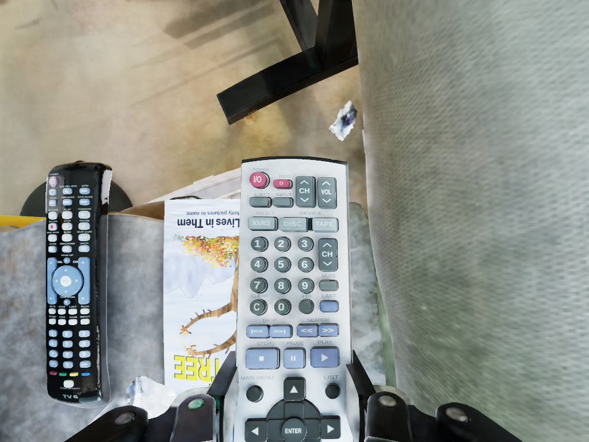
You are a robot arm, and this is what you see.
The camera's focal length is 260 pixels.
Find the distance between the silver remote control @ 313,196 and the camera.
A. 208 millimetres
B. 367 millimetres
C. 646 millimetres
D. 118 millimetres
D

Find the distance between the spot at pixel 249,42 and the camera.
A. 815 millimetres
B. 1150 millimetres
A

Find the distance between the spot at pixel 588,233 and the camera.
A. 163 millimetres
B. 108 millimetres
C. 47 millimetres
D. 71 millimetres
B

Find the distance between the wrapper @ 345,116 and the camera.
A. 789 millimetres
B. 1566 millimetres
A

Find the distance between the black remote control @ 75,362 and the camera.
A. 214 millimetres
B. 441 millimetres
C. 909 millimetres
A

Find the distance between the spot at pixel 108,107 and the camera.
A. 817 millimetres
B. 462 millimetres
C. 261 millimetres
A

